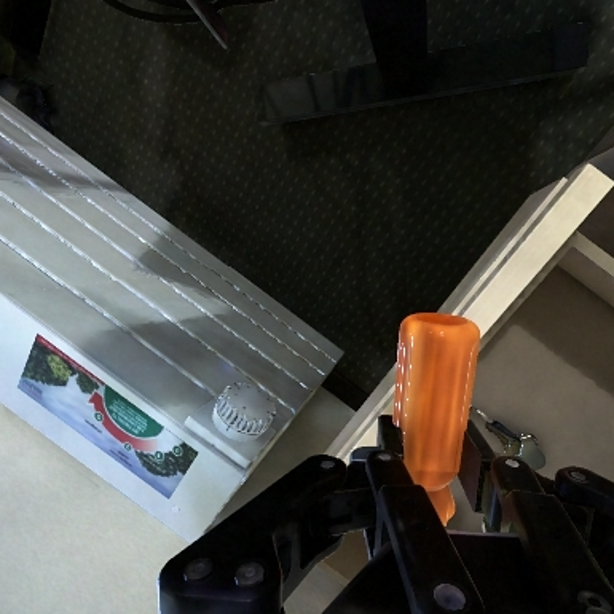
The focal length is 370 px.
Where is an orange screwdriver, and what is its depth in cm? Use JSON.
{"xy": [450, 353], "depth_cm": 13.2}
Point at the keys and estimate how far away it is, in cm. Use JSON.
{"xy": [517, 444], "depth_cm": 36.3}
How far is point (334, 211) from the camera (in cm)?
87.2
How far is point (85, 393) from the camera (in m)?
0.382
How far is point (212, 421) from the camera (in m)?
0.387
